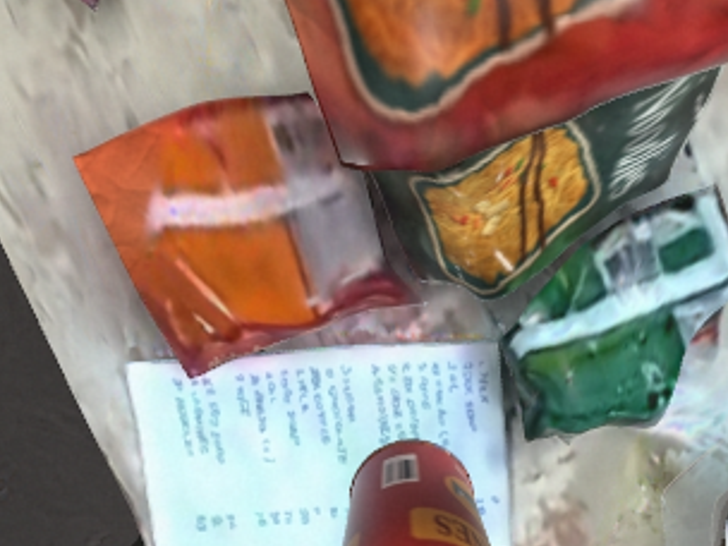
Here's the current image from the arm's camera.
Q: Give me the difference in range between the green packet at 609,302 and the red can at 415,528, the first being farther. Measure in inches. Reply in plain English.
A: Estimated 3.4 in.
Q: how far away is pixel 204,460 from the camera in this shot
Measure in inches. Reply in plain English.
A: I'd say 10.1 in.
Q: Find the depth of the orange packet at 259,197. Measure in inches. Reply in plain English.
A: About 9.1 in from the camera.
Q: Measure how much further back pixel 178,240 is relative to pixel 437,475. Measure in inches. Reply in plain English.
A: Depth difference is 2.9 in.
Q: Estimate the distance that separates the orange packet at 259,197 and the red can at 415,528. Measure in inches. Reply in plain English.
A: Around 6.4 in.
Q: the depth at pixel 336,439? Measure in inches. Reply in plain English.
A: 9.9 in.
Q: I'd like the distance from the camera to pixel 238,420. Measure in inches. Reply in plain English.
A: Approximately 10.1 in.
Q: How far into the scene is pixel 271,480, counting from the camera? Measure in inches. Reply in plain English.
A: It's 10.0 in away.
